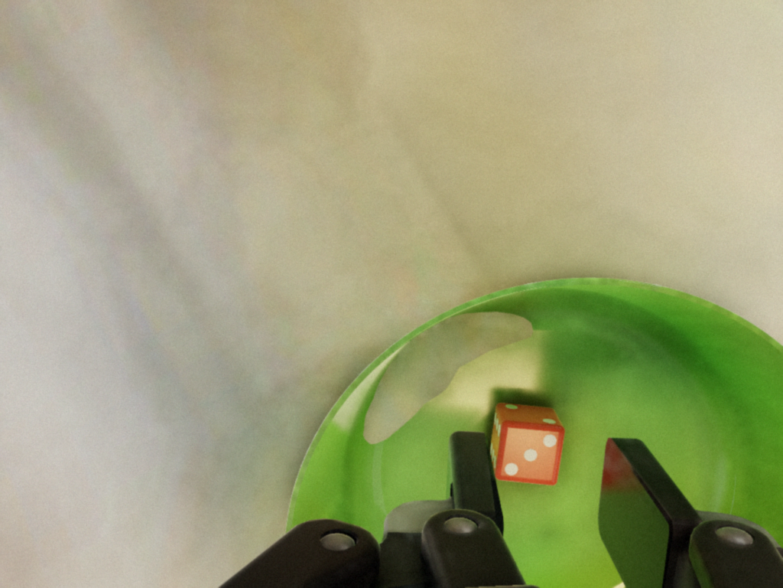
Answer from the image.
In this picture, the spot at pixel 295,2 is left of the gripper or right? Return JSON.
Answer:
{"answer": "left"}
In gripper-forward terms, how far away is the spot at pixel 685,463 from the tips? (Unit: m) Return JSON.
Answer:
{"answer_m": 0.041}
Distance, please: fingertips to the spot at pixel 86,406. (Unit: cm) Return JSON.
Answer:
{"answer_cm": 10.8}
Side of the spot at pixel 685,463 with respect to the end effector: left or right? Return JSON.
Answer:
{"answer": "right"}
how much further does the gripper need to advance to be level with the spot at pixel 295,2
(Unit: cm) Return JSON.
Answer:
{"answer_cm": 3.7}
